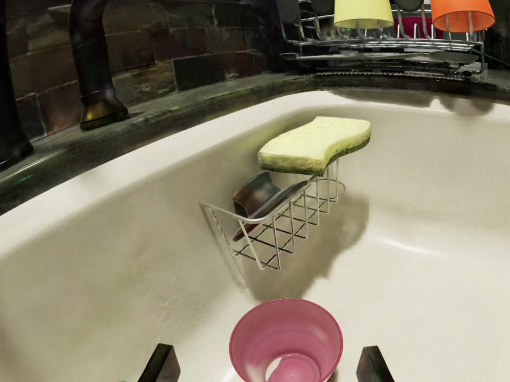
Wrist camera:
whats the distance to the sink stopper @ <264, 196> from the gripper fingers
0.125 m, roughly.
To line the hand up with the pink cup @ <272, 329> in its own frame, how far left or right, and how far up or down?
You'd move 0.003 m to the right and 0.054 m down.
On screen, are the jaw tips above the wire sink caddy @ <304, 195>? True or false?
False.
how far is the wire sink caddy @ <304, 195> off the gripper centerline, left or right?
About 0.030 m to the right.
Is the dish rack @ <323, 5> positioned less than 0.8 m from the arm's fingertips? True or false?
true
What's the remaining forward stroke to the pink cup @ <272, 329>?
The pink cup @ <272, 329>: 0.075 m.
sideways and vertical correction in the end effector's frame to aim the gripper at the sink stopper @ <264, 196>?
The sideways and vertical offset from the gripper's axis to the sink stopper @ <264, 196> is 0.004 m to the left and 0.053 m up.
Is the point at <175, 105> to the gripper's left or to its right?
Left, as far as I can tell.
